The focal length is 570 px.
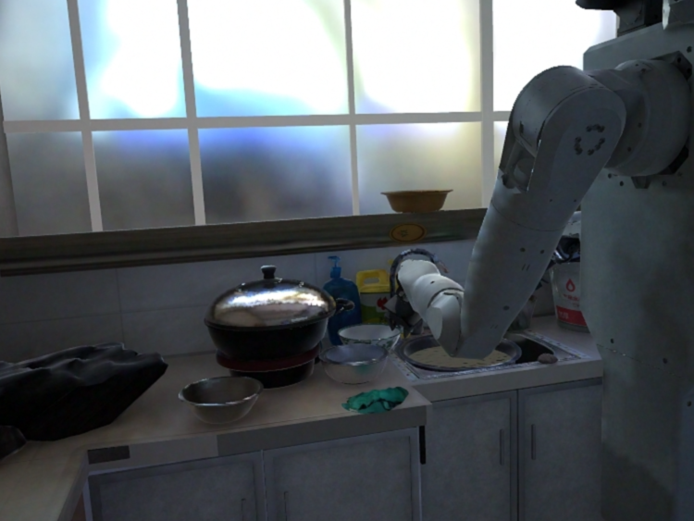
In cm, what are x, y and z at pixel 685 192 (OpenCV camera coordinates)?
(43.4, -8.7, 73.5)

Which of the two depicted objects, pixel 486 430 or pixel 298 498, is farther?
pixel 486 430

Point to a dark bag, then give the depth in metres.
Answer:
[53, 385], 1.226 metres

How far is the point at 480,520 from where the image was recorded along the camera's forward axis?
1549mm

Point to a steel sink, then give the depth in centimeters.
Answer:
(527,349), 181.2 centimeters

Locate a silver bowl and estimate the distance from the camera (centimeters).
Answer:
(340,372), 142.3 centimeters

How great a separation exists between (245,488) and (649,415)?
828mm

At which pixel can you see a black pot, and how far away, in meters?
(254,354), 1.394 meters

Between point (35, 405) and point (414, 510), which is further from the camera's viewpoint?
point (414, 510)

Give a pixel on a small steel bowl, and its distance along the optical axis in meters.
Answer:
(216,392), 1.364 meters

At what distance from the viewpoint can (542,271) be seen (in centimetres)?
86.1

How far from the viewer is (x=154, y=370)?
131.8 cm

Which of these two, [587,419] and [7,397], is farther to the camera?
[587,419]

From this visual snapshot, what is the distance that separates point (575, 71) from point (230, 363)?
102.5cm

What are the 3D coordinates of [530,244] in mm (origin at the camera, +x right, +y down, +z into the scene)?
(260, -22, 813)

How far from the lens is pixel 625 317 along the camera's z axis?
858mm

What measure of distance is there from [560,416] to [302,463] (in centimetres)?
74.2

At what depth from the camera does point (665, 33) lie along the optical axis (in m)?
0.74

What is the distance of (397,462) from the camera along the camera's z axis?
132.9 centimetres

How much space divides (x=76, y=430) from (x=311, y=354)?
0.55 m

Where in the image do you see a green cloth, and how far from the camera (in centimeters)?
[376, 397], 131.7 centimeters

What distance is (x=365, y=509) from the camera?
1.33 metres

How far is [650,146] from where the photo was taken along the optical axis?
2.405 ft
